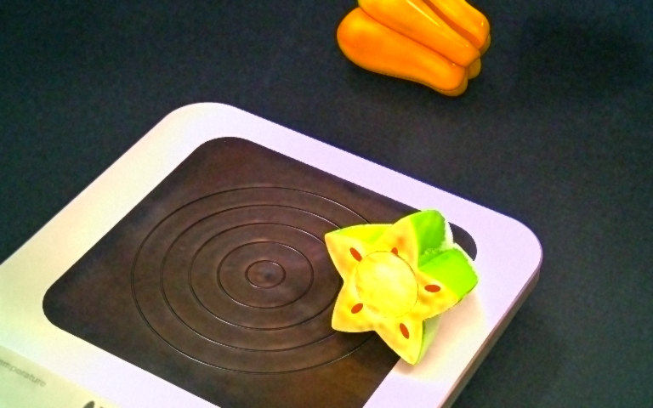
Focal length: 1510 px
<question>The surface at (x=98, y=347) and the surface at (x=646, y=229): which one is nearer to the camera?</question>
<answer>surface at (x=98, y=347)</answer>
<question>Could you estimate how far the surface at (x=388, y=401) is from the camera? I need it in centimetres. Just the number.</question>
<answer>46.6</answer>
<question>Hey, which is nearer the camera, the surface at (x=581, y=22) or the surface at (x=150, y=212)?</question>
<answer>surface at (x=150, y=212)</answer>
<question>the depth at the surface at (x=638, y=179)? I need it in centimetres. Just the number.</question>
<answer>60.2</answer>
